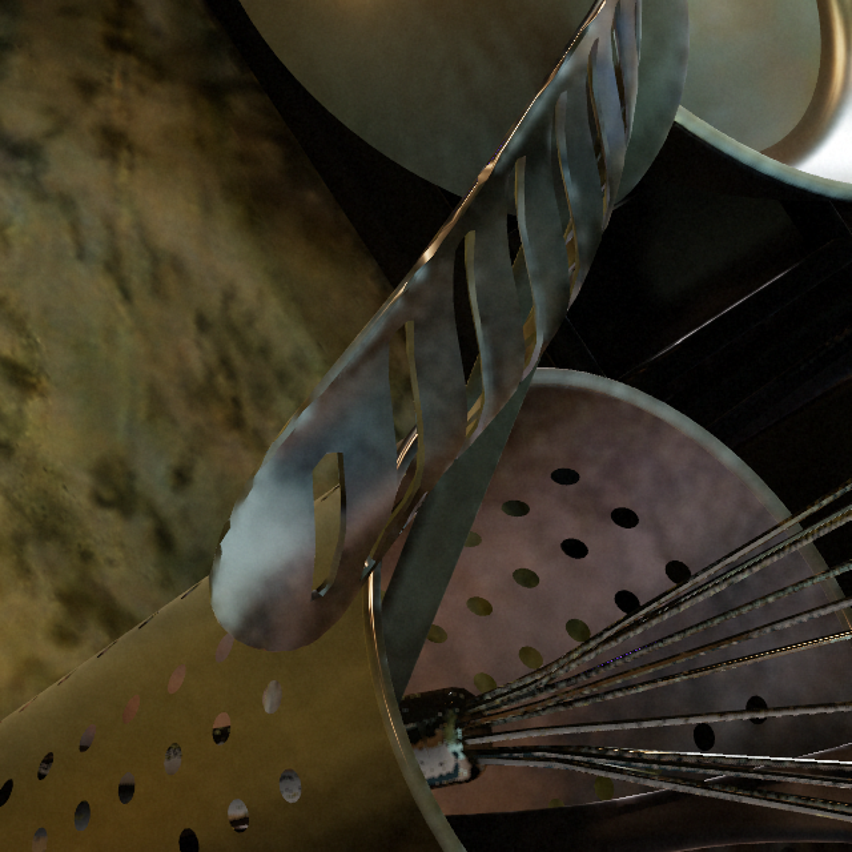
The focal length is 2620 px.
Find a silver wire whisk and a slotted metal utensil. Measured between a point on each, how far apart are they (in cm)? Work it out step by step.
Silver wire whisk: pixel (447, 759), depth ≈ 48.5 cm
Slotted metal utensil: pixel (272, 581), depth ≈ 35.1 cm
Offset across the image ≈ 4.8 cm
Depth offset = 48.5 − 35.1 = 13.4 cm
Total distance = √(offset across the image² + depth offset²) = √(4.8² + 13.4²) = 14.2 cm
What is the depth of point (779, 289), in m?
0.794
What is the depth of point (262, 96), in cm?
72.4
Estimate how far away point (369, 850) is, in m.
0.415
